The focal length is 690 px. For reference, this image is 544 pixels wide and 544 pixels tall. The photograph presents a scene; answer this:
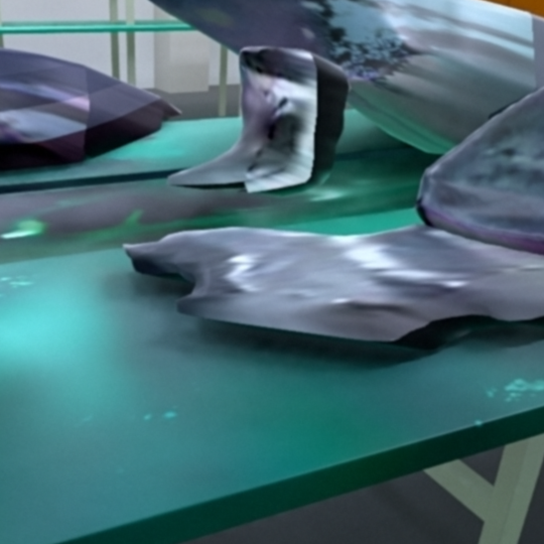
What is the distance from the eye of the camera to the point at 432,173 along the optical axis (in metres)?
0.764

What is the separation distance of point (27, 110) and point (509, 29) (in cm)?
80.7

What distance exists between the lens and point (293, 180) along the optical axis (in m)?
0.950

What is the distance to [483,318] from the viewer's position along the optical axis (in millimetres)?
593

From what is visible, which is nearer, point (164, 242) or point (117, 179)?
point (164, 242)

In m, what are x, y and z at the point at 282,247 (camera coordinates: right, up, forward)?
(0.009, 0.022, 0.668)

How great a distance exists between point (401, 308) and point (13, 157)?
702 mm

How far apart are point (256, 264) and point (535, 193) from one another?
28.9 centimetres

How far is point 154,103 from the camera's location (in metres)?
1.435

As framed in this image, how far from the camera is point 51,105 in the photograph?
1081mm

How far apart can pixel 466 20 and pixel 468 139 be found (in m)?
0.457

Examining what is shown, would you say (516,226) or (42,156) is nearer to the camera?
(516,226)

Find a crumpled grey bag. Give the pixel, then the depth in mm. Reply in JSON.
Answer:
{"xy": [346, 287], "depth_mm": 584}

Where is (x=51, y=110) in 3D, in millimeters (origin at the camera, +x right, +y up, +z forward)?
(-344, 252, 1078)

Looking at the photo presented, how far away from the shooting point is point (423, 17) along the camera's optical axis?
1.100 metres

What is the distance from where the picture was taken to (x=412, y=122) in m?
1.097

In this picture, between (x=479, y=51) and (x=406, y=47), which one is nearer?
(x=406, y=47)

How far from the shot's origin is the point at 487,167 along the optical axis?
2.476 ft
